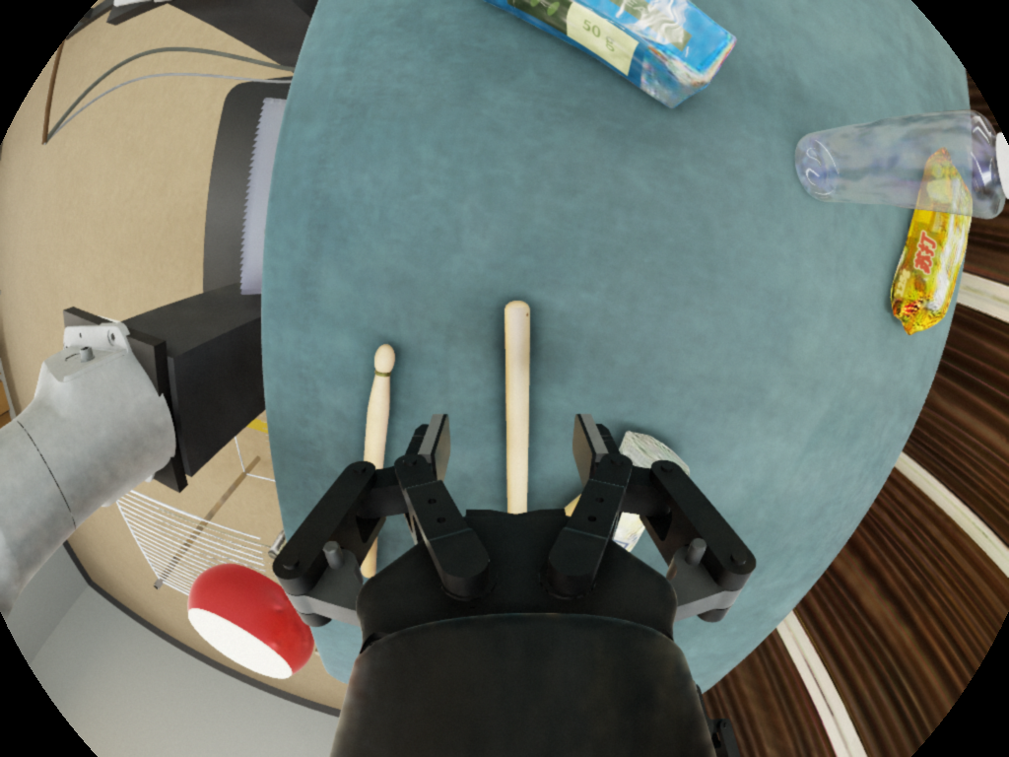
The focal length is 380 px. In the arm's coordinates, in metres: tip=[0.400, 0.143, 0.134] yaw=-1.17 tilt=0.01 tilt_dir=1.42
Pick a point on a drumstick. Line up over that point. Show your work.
Drumstick: at (515, 312)
Going straight down, the gripper lands at: (511, 378)
Gap right in the image ≈ 0.003 m
Gap up in the image ≈ 0.042 m
Image right, in the arm's axes = (cos(yaw), sin(yaw)) = (cos(-1.17), sin(-1.17)) = (0.390, -0.921)
Image up, in the arm's axes = (-sin(yaw), cos(yaw)) = (0.921, 0.390)
Move = gap right · image right + gap up · image up = 0.003 · (0.390, -0.921) + 0.042 · (0.921, 0.390) = (0.040, 0.014) m
Target = tip + move = (0.400, 0.143) + (0.040, 0.014) = (0.440, 0.157) m
Length of the move = √(0.040² + 0.014²) = 0.042 m
Lined up before the move (within 0.02 m)? 0.042 ≥ 0.02, so no
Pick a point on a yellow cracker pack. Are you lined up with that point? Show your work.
Yellow cracker pack: at (929, 291)
Going straight down, the gripper lands at: (511, 378)
Gap right in the image ≈ 0.362 m
Gap up in the image ≈ 0.094 m
Image right, in the arm's axes = (cos(yaw), sin(yaw)) = (cos(-1.17), sin(-1.17)) = (0.390, -0.921)
Image up, in the arm's axes = (-sin(yaw), cos(yaw)) = (0.921, 0.390)
Move = gap right · image right + gap up · image up = 0.362 · (0.390, -0.921) + 0.094 · (0.921, 0.390) = (0.228, -0.297) m
Target = tip + move = (0.400, 0.143) + (0.228, -0.297) = (0.628, -0.154) m
Length of the move = √(0.228² + (-0.297)²) = 0.374 m
Lined up (within 0.02 m)? 0.374 ≥ 0.02, so no
